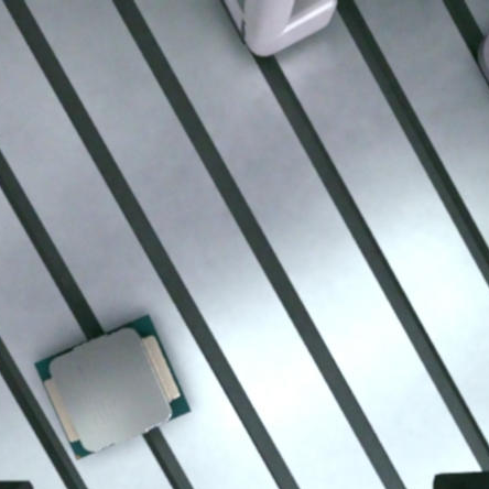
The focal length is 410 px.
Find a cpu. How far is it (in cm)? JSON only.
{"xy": [86, 401], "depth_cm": 17.3}
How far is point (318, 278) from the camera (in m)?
0.177
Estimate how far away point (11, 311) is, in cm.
17.8
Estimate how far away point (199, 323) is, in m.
0.186
